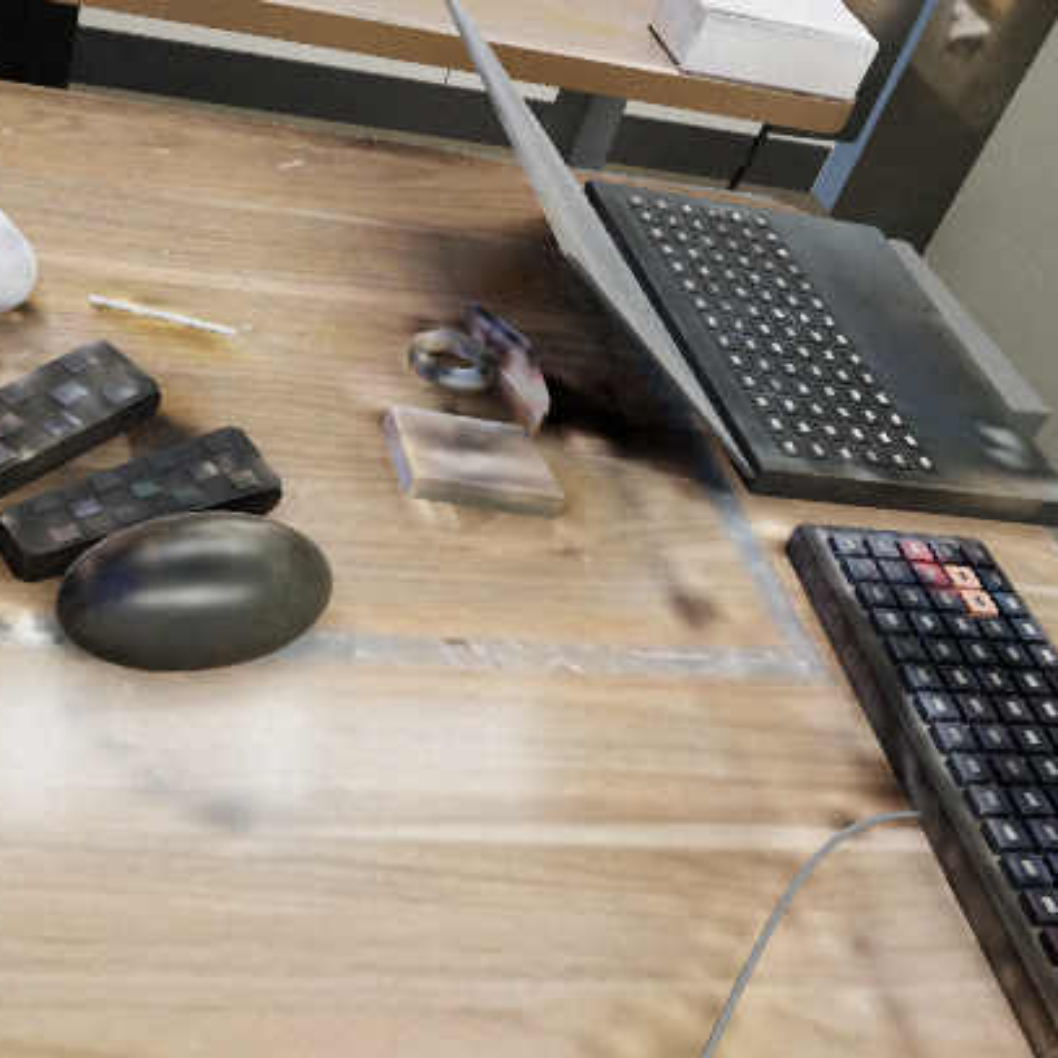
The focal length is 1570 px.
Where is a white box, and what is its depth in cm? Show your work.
Location: (825, 61)
Opposite edges: (653, 11), (873, 58)
Size in the image = sqrt((873 - 653)^2 + (58 - 11)^2) = 225 px
Actual size ≈ 15.5 cm
Distance = focal length * actual size / size in the image = 1570 * 15.5 / 225 = 108.2 cm
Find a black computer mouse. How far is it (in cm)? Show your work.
Location: (245, 601)
Opposite edges: (57, 592), (332, 592)
Size in the image = 332 - 57 = 275 px
Actual size ≈ 11.3 cm
Distance = focal length * actual size / size in the image = 1570 * 11.3 / 275 = 64.5 cm
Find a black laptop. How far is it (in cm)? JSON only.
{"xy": [864, 373], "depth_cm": 93.0}
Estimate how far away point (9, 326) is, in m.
0.760
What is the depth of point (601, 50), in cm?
105.4
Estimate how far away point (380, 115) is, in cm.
284.7
